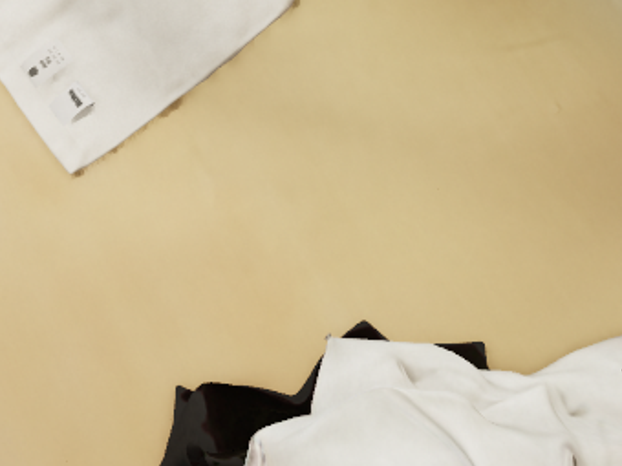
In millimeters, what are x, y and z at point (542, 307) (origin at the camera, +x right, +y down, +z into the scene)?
(206, 68, 1011)

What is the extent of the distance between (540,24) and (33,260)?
544mm

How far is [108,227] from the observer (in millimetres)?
1070

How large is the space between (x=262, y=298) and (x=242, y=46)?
0.862 ft

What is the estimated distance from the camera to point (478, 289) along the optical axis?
1021 millimetres

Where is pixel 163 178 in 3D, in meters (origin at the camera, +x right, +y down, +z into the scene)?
(-0.147, -0.055, 1.080)

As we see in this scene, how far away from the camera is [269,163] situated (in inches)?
42.27

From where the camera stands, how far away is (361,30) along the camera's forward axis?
1104mm

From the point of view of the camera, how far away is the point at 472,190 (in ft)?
3.437

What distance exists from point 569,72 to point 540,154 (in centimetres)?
8.6

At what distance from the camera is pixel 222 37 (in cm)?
111.1

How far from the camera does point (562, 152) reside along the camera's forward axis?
1.050 metres

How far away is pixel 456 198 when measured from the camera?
1.047 metres
